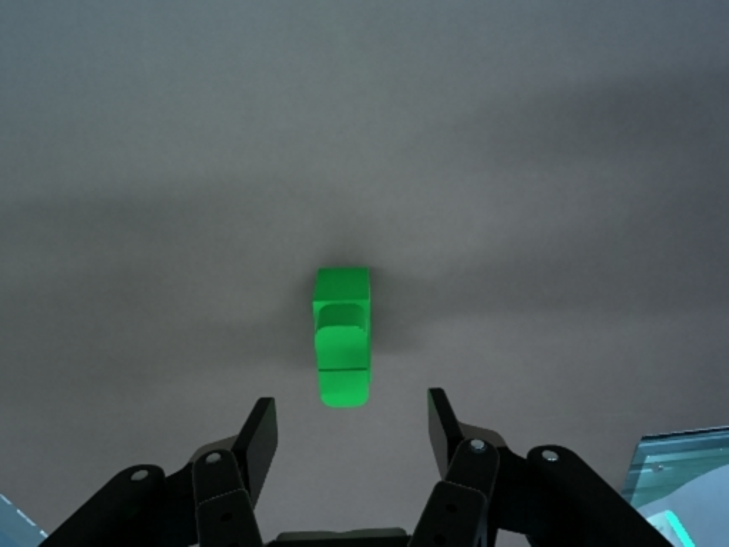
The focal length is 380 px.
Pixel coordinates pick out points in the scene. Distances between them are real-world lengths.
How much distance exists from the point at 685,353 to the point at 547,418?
0.109 m

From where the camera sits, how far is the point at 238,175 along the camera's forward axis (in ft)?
0.692

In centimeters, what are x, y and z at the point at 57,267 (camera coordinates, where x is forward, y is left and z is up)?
(23.8, 18.9, 0.4)

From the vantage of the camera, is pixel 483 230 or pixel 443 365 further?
pixel 443 365

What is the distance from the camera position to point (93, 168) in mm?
208

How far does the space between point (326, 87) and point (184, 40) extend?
2.68 inches

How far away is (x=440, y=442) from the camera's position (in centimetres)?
13.1

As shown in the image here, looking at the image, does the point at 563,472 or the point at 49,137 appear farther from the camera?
the point at 49,137

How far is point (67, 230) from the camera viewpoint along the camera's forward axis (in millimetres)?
225

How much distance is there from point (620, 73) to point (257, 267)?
0.220 meters

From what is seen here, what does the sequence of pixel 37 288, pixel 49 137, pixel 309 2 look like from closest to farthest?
pixel 309 2 → pixel 49 137 → pixel 37 288

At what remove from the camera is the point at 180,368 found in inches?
11.08

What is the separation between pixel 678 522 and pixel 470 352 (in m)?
0.246

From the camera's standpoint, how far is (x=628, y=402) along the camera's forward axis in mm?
308

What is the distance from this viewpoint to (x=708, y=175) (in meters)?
0.215

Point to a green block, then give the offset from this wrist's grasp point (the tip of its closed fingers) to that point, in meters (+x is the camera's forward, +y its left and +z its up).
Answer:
(339, 306), offset (0.043, 0.008, 0.039)

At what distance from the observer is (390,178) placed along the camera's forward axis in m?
0.213

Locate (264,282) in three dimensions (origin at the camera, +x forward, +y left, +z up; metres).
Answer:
(0.246, 0.064, -0.006)
